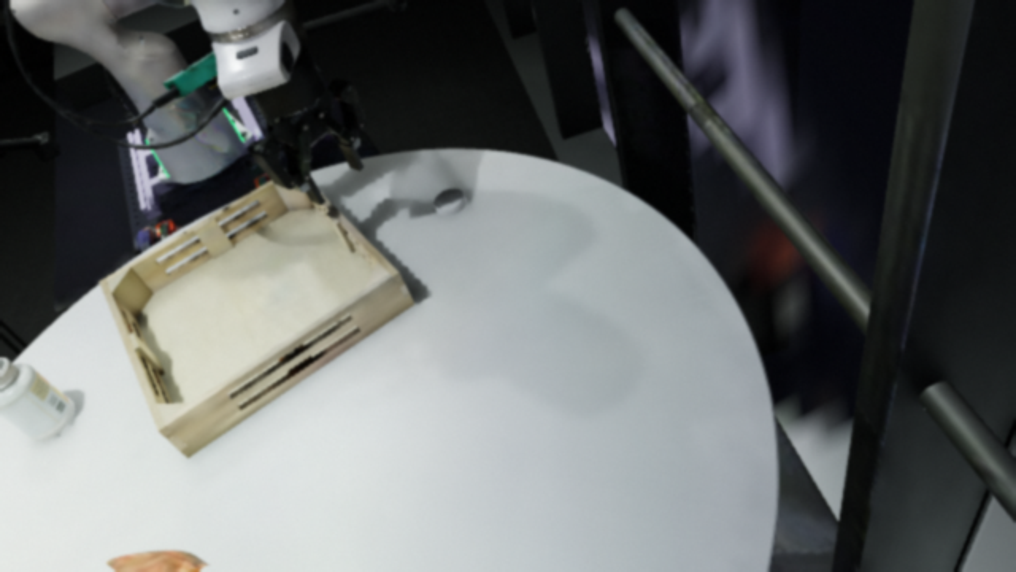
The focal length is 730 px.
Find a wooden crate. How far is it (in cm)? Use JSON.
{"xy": [237, 328], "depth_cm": 86.4}
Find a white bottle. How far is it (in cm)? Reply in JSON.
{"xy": [40, 399], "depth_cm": 79.1}
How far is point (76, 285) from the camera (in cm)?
123.2
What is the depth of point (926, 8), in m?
0.518
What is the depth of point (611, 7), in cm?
153.7
